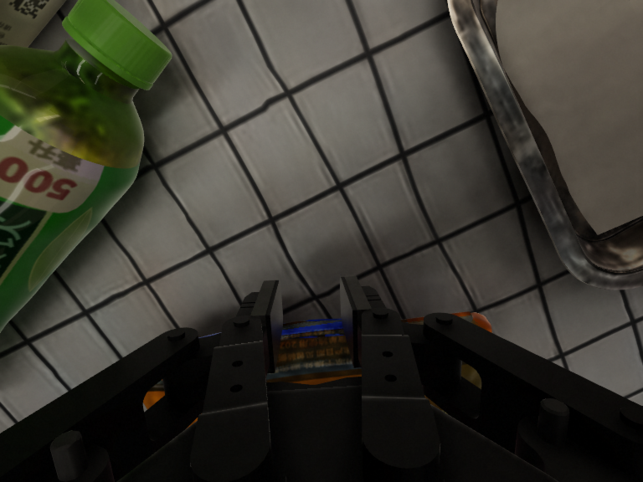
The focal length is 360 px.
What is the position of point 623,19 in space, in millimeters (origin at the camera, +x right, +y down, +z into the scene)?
(129, -94, 153)

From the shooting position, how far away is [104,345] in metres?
0.195

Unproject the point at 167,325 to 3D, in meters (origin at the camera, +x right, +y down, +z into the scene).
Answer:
(-0.083, 0.046, 0.193)

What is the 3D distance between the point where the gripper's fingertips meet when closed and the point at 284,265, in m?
0.040

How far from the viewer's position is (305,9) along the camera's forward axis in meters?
0.154

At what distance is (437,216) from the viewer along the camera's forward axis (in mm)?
182

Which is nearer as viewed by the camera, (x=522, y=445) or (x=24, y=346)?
(x=522, y=445)

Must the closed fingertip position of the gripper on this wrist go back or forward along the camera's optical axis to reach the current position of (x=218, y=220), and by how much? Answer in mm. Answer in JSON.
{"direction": "forward", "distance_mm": 26}

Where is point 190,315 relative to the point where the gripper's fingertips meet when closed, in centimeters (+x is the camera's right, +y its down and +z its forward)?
(-6.6, 1.2, 4.0)

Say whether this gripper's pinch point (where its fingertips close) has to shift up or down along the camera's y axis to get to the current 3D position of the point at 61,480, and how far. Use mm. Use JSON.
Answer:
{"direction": "down", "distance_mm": 18}

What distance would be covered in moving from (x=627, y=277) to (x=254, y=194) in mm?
185

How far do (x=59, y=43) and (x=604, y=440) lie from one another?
0.223 metres

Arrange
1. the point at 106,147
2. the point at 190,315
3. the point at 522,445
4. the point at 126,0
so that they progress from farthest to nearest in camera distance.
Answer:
1. the point at 190,315
2. the point at 126,0
3. the point at 106,147
4. the point at 522,445

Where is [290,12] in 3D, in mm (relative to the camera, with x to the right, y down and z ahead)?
(-14, -98, 154)

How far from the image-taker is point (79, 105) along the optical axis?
0.117 m

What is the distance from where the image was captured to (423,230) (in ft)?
0.602

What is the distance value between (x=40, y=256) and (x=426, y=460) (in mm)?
153

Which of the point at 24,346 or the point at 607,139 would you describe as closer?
the point at 607,139

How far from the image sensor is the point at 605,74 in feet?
0.521

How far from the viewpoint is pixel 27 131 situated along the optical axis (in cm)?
10.8

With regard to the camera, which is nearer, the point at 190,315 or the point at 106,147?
the point at 106,147

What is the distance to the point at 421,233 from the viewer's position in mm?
184

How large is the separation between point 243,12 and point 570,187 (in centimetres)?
17.2

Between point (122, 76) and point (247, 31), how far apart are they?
0.198ft

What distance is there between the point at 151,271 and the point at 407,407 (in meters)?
0.160

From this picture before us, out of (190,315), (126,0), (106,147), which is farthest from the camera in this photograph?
(190,315)

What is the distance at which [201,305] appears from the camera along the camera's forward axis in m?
0.190
